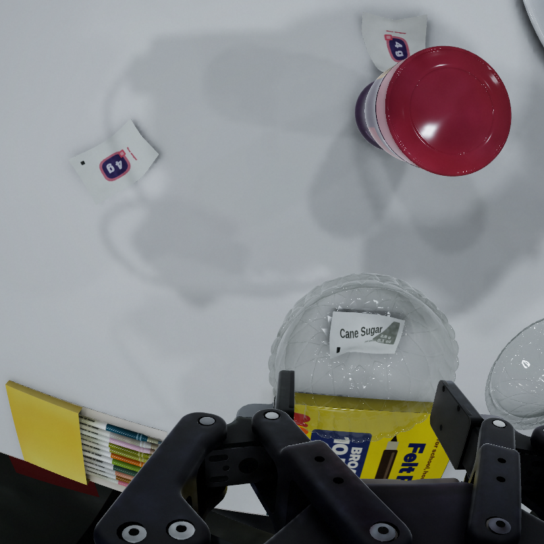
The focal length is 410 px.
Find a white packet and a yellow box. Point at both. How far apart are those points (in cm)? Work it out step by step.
White packet: pixel (380, 336), depth ≈ 29.3 cm
Yellow box: pixel (43, 415), depth ≈ 35.6 cm
Difference in the image plane ≈ 33.3 cm
Depth difference = 35.6 - 29.3 = 6.3 cm
Straight-line distance = √(difference in the image plane² + depth difference²) = √(33.3² + 6.3²) = 33.9 cm
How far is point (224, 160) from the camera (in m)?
0.251
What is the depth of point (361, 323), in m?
0.291
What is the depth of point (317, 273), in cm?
28.5
